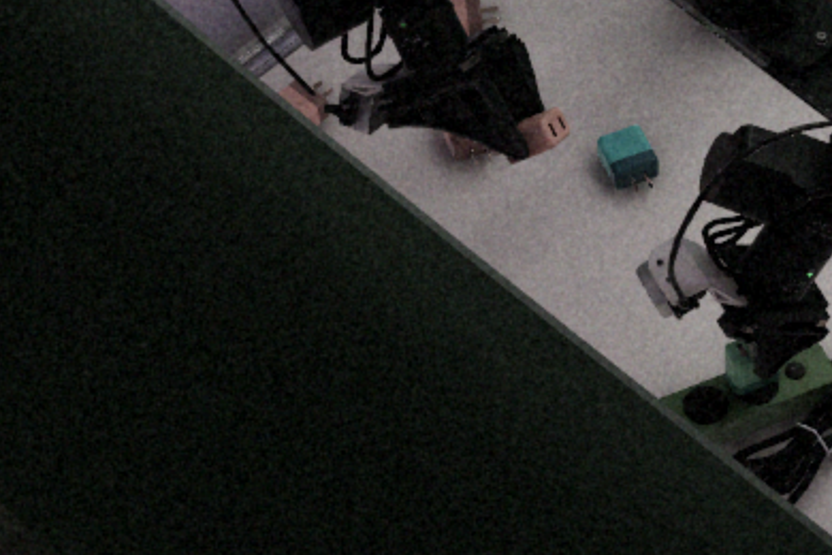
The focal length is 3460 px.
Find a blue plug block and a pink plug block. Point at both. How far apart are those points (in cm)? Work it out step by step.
Blue plug block: pixel (632, 152), depth ≈ 299.0 cm
Pink plug block: pixel (549, 127), depth ≈ 281.0 cm
Difference across the image ≈ 8.8 cm
Depth difference = 299.0 − 281.0 = 18.0 cm
Distance = √(difference across the image² + depth difference²) = √(8.8² + 18.0²) = 20.0 cm
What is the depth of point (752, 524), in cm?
175.3
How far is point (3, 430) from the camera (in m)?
2.83
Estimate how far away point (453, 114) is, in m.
2.83
